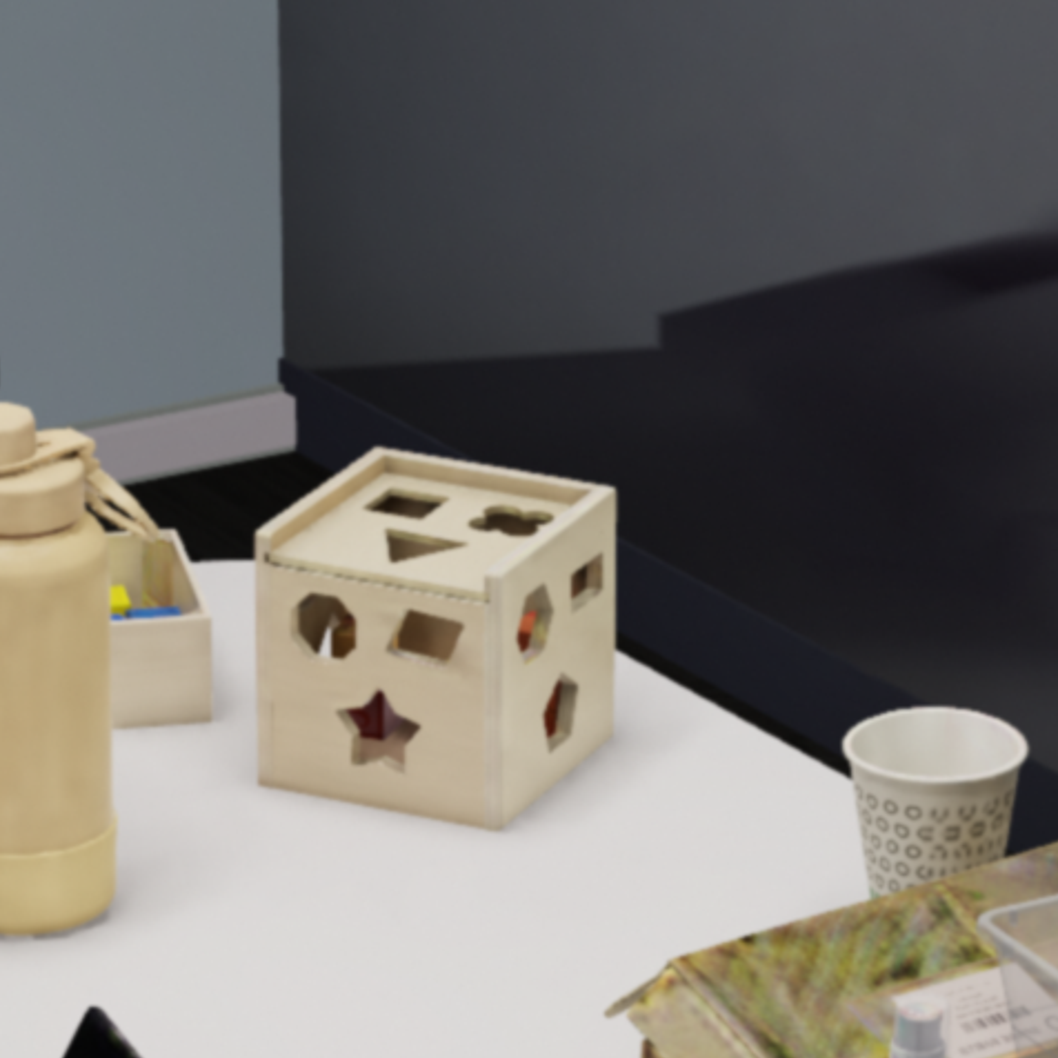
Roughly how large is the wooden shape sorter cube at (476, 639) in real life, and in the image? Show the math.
Actual size ≈ 19.4 cm
Opposite edges: (255, 639), (615, 639)
Size in pixels = 615 − 255 = 360 px
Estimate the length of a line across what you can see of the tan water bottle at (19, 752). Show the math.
Actual size ≈ 20.6 cm
Opposite edges: (13, 536), (25, 935)
Size in pixels = √((25 − 13)² + (935 − 536)²) = 399 px
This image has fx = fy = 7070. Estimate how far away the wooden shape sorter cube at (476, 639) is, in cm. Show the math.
Depth = focal length × actual size / size in pixels = 7070 × 19.4 / 360 = 381.0 cm
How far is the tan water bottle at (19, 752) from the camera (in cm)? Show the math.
Depth = focal length × actual size / size in pixels = 7070 × 20.6 / 399 = 365.0 cm
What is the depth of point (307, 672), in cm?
362.4
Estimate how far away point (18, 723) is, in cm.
343.5
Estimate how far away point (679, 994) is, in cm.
324.9
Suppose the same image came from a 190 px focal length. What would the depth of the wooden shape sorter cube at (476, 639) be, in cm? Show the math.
Depth = focal length × actual size / size in pixels = 190 × 19.4 / 360 = 10.2 cm
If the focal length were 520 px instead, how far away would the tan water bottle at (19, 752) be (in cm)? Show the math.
Depth = focal length × actual size / size in pixels = 520 × 20.6 / 399 = 26.8 cm
